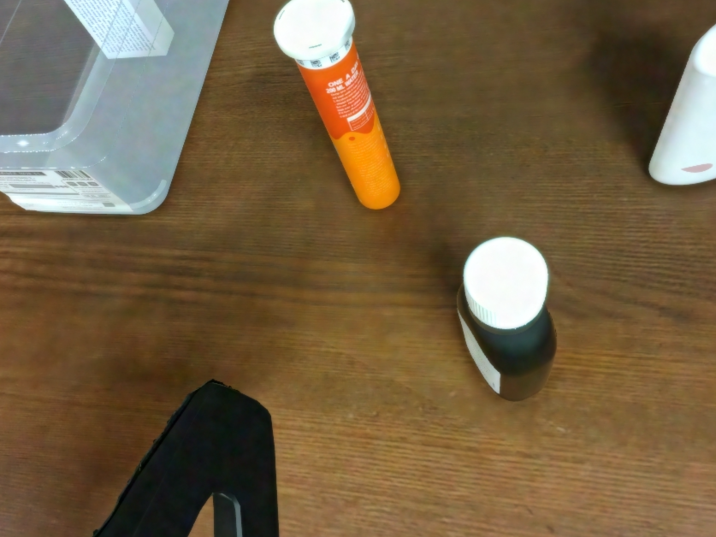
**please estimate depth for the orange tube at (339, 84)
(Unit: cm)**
around 25.8 cm

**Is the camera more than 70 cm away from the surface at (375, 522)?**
no

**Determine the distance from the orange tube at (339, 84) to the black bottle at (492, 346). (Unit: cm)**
around 13.2 cm

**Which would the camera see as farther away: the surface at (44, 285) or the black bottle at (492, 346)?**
the surface at (44, 285)

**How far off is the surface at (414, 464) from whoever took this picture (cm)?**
around 29.4 cm

